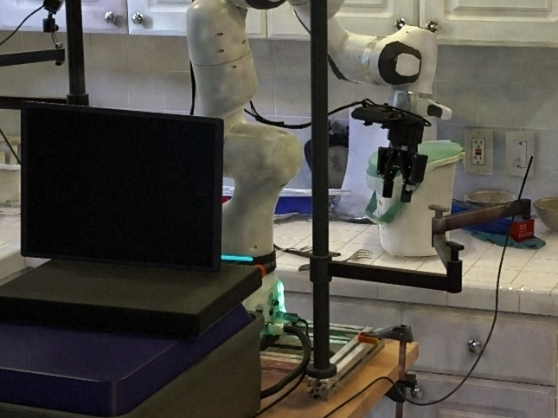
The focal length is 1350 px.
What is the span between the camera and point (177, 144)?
222.9 centimetres

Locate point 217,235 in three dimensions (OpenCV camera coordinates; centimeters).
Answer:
(-10.1, 4.4, 222.6)

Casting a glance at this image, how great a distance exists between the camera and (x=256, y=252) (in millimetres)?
2527

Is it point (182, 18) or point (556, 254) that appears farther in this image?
point (182, 18)

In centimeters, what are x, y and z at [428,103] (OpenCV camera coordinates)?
(30.2, -21.3, 271.1)

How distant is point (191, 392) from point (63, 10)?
167.7 cm

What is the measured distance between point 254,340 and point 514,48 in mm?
1412

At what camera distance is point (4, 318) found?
214.6cm

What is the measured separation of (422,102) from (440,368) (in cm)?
61.5

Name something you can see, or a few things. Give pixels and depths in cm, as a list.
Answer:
- laptop (157, 206): 225.5 cm

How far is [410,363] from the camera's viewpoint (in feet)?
8.468

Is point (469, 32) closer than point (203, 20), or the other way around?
point (203, 20)

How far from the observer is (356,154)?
3.468 m

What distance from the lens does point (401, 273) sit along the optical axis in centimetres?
223.3

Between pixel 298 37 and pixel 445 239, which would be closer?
pixel 445 239

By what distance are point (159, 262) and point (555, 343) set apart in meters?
0.992

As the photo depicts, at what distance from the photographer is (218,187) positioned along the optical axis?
2215 mm

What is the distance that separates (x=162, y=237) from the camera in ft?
7.410
